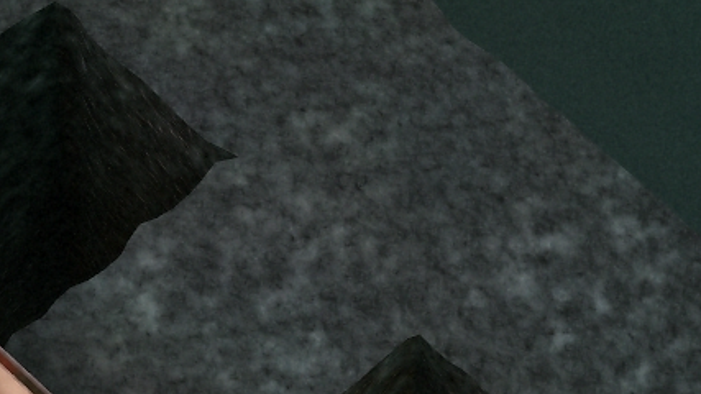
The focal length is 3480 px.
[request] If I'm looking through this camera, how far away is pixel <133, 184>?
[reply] 55.4 centimeters
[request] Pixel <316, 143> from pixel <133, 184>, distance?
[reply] 4.6 centimeters
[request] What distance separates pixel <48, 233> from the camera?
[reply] 59.0 centimeters
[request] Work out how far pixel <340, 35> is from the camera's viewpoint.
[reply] 52.9 centimeters
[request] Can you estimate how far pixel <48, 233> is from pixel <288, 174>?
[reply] 8.5 centimeters
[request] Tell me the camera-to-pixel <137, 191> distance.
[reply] 55.5 centimeters
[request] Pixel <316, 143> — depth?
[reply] 51.9 centimeters
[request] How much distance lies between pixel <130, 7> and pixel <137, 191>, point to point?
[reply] 3.8 centimeters
